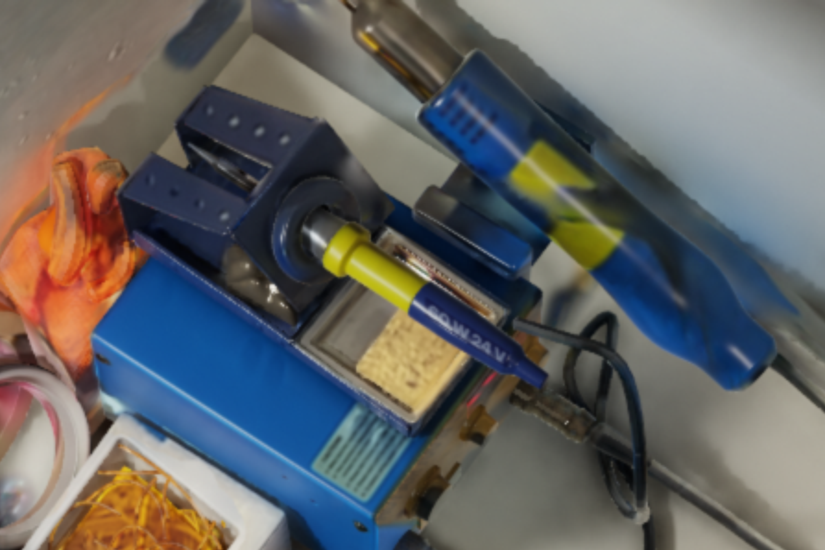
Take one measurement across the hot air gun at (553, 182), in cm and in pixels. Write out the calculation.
Actual size ≈ 4.2 cm
Endpoints: (523, 215), (584, 150)
Size in the image = √((584 − 523)² + (215 − 150)²) = 89 px
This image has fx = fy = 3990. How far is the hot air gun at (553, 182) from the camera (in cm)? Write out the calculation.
Depth = focal length × actual size ÷ size in the image = 3990 × 4.2 ÷ 89 = 188.3 cm
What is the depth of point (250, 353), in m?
1.871
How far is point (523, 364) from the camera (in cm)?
179.8
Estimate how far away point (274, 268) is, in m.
1.835
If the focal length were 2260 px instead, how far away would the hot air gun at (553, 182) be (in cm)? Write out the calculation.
Depth = focal length × actual size ÷ size in the image = 2260 × 4.2 ÷ 89 = 106.7 cm
